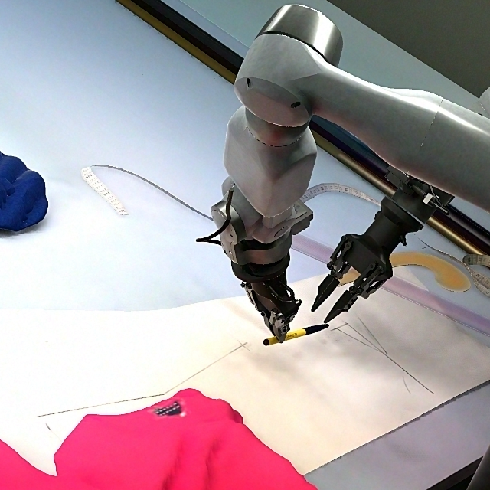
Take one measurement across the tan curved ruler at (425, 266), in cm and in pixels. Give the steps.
True span ~ 14.1 cm
Endpoints: (393, 253), (470, 285)
Span in the image = sqrt((470 - 393)**2 + (285 - 253)**2) = 83 px
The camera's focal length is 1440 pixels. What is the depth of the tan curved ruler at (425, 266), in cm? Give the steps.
Depth = focal length * true span / span in the image = 1440 * 14.1 / 83 = 244.6 cm
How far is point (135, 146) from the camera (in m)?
2.49
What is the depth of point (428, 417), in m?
2.08
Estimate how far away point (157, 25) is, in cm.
290.4
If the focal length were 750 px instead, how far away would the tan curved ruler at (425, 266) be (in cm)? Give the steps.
Depth = focal length * true span / span in the image = 750 * 14.1 / 83 = 127.4 cm
